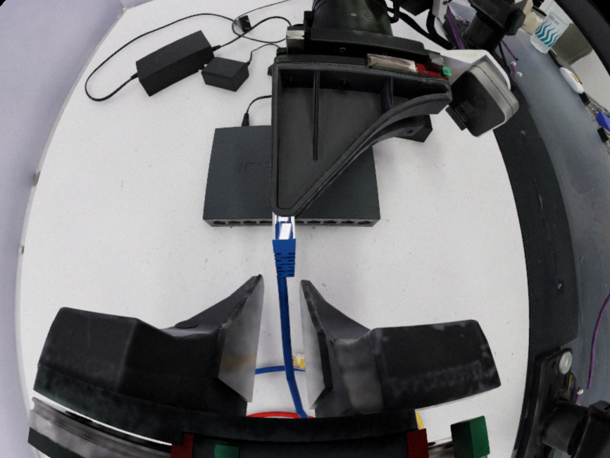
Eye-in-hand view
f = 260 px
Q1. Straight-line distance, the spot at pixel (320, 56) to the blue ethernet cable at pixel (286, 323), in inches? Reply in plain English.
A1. About 5.8 inches.

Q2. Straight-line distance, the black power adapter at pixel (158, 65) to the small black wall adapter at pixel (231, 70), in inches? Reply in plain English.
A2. About 4.2 inches.

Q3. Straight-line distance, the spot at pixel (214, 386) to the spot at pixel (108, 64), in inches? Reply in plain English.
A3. About 21.8 inches.

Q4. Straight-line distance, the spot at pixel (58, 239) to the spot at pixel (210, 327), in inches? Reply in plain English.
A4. About 13.3 inches.

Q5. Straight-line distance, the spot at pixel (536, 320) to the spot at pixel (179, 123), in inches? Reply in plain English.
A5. About 20.2 inches.

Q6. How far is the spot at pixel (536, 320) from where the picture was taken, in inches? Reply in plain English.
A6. Close to 9.0 inches.

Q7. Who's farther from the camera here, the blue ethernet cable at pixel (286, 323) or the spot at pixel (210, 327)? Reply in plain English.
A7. The blue ethernet cable at pixel (286, 323).

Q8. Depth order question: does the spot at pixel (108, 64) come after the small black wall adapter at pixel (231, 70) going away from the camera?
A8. Yes.

